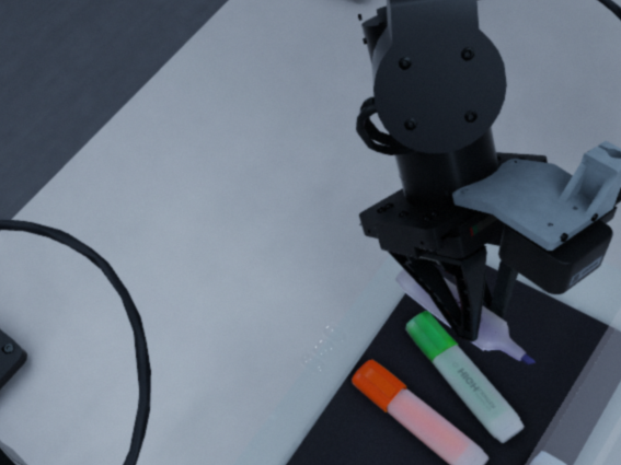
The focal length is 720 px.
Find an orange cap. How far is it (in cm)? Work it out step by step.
Location: (380, 380)
Edges: (359, 367), (394, 397)
Apparent size = sqrt((394 - 359)^2 + (397 - 367)^2) = 46 px
Physical size: about 3.6 cm
Depth = focal length * physical size / apparent size = 720 * 3.6 / 46 = 56.3 cm
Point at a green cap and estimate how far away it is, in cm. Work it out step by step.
Location: (428, 339)
Edges: (412, 317), (443, 351)
Apparent size = sqrt((443 - 412)^2 + (351 - 317)^2) = 46 px
Physical size: about 3.7 cm
Depth = focal length * physical size / apparent size = 720 * 3.7 / 46 = 57.9 cm
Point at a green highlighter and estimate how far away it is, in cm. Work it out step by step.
Location: (447, 362)
Edges: (443, 352), (513, 435)
Apparent size = sqrt((513 - 443)^2 + (435 - 352)^2) = 109 px
Physical size: about 8.1 cm
Depth = focal length * physical size / apparent size = 720 * 8.1 / 109 = 53.5 cm
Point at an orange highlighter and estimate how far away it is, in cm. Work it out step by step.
Location: (457, 452)
Edges: (427, 445), (447, 421)
Apparent size = sqrt((447 - 427)^2 + (445 - 421)^2) = 31 px
Physical size: about 2.4 cm
Depth = focal length * physical size / apparent size = 720 * 2.4 / 31 = 55.7 cm
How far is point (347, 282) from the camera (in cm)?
63.4
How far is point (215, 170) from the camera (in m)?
0.718
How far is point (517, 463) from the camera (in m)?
0.530
